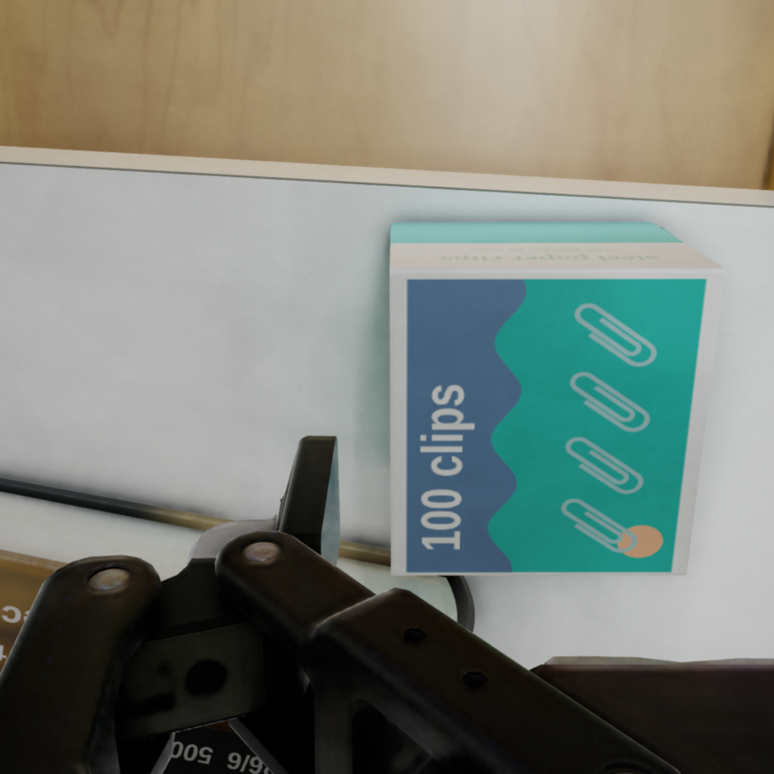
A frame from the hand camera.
Q: How big is the gap between the gripper tips and the spot at (427, 537)? Use cm.
A: About 4.3 cm.
Q: How much further along its pointing direction must the tool tip go to reach the level of the spot at (63, 510)? Use cm.
A: About 6.5 cm.
Q: Give the lateral move that would center the gripper on the spot at (63, 510). Use cm.
A: 13.0 cm left.
Q: What's the remaining forward stroke to the spot at (528, 611)? Use cm.
A: About 7.4 cm.
Q: Seen from my wrist camera, is the spot at (528, 611) above or below my line, and how far? Use cm.
A: 9.0 cm down.
Q: In the hand cam, gripper up or down to aim squarely at the spot at (63, 510)?
A: Down.
